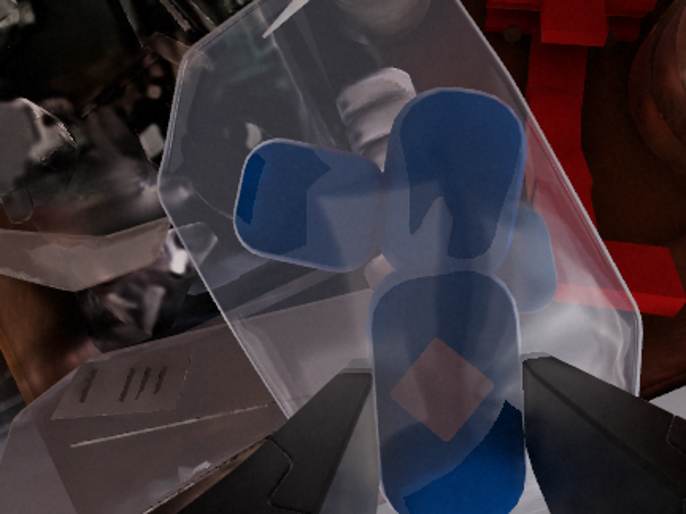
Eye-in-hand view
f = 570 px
Prompt: Out of the point at <643, 435> and the point at <184, 257>, which is closer in? Answer in a sentence.
Response: Of the two, the point at <643, 435> and the point at <184, 257>, the one nearest the camera is the point at <643, 435>.

Prompt: how much deeper in the frame is the point at <84, 56> than the point at <315, 492>
Answer in a sentence.
Response: Compared with the point at <315, 492>, the point at <84, 56> is farther from the lens by 0.103 m.

Prompt: What's the distance from my viewpoint to the point at <150, 373>? Answer in a sentence.
Response: Seen from the camera, the point at <150, 373> lies at a depth of 0.162 m.

Prompt: Which one is more in the foreground, the point at <161, 94> or the point at <643, 53>? Answer in a sentence.
Response: Between the point at <161, 94> and the point at <643, 53>, the lens is nearest to the point at <161, 94>.

